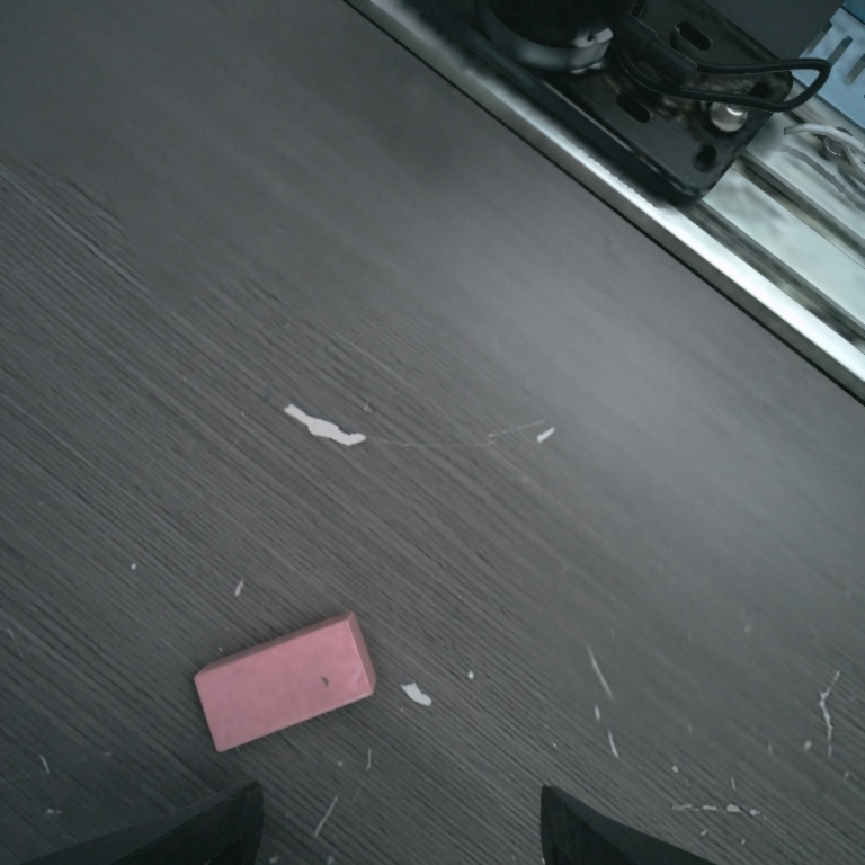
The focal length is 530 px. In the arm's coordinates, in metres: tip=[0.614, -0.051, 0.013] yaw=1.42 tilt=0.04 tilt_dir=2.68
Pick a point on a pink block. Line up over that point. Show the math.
Pink block: at (269, 694)
Where the gripper would land: (409, 713)
Gap right in the image ≈ -0.051 m
Gap up in the image ≈ 0.014 m
Image right, in the arm's axes = (cos(yaw), sin(yaw)) = (cos(1.42), sin(1.42)) = (0.150, 0.989)
Image up, in the arm's axes = (-sin(yaw), cos(yaw)) = (-0.989, 0.150)
Move = gap right × image right + gap up × image up = -0.051 × (0.150, 0.989) + 0.014 × (-0.989, 0.150) = (-0.021, -0.048) m
Target = tip + move = (0.614, -0.051) + (-0.021, -0.048) = (0.593, -0.099) m
Distance to move = √((-0.021)² + (-0.048)²) = 0.052 m
Lined up before moving (within 0.02 m)? 0.052 ≥ 0.02, so no
